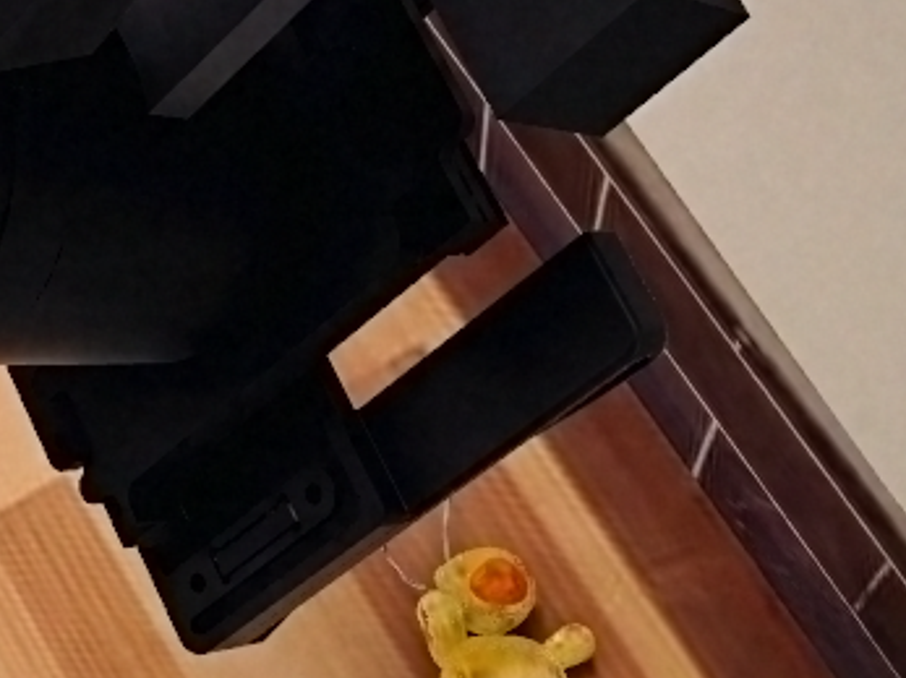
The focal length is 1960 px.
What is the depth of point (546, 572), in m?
0.609
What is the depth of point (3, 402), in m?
0.626
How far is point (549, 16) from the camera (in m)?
0.229
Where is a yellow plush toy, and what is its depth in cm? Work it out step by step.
Location: (492, 593)
Edge pixels: (431, 650), (584, 662)
Apparent span = √((584 − 431)² + (662 − 650)²) = 153 px
Real span ≈ 4.7 cm
Depth = focal length × real span / apparent span = 1960 × 4.7 / 153 = 60.2 cm
